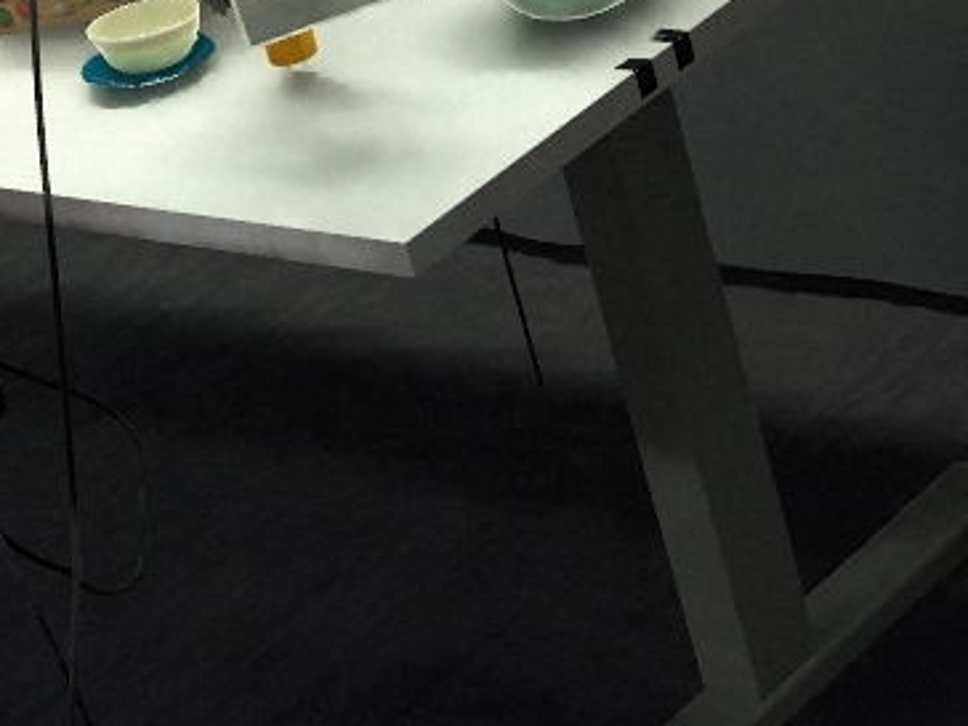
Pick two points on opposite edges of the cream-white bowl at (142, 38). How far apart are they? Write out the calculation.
Real size: about 7.5 cm
Opposite edges: (98, 48), (199, 23)
Size in the image = sqrt((199 - 98)^2 + (48 - 23)^2) = 104 px
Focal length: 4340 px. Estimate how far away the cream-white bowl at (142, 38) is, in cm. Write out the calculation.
Depth = focal length * real size / size in the image = 4340 * 7.5 / 104 = 313.0 cm
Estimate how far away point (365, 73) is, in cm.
305.2
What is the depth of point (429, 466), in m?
4.18
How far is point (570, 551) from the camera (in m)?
3.96
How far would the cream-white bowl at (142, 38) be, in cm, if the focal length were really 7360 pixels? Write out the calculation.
Depth = focal length * real size / size in the image = 7360 * 7.5 / 104 = 530.8 cm
